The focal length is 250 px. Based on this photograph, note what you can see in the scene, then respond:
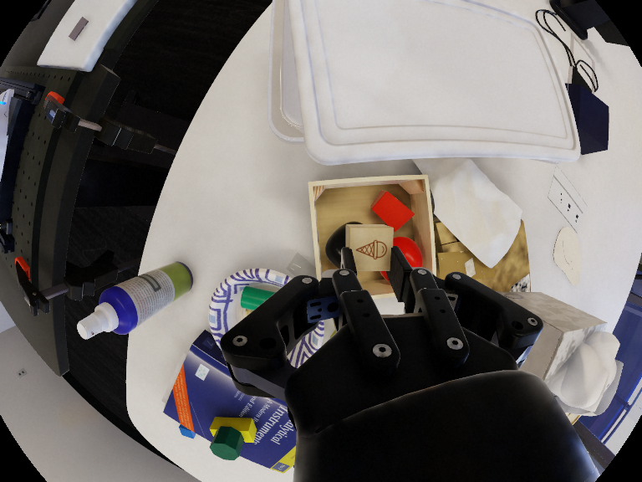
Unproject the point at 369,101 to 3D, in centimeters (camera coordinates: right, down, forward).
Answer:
(4.0, -11.3, 18.1)

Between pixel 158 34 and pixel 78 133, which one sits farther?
pixel 158 34

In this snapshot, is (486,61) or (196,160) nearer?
(486,61)

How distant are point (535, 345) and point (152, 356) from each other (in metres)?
0.548

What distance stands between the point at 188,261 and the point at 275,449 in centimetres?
33.1

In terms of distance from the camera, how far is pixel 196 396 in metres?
0.295

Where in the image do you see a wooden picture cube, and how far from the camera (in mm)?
[364,250], 160 mm

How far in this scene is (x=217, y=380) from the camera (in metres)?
0.294

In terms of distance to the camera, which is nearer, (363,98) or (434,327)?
(434,327)

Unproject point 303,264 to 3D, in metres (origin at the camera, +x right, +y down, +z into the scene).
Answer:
(-0.023, 0.029, 0.318)

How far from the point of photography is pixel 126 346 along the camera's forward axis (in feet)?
3.870

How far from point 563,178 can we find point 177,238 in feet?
2.146

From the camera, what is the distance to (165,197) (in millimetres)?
307

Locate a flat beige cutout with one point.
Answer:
(563, 244)

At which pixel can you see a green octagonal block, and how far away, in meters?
(233, 439), 0.248 meters

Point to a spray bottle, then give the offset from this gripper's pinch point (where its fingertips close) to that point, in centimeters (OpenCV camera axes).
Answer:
[140,289], offset (-21.9, 3.8, 3.9)

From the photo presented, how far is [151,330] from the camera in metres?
0.335

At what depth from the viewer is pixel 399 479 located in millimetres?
24

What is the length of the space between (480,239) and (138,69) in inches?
69.50

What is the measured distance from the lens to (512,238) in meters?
0.243

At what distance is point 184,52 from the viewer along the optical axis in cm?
95.4

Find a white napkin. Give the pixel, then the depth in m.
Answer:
[493,216], 0.247 m
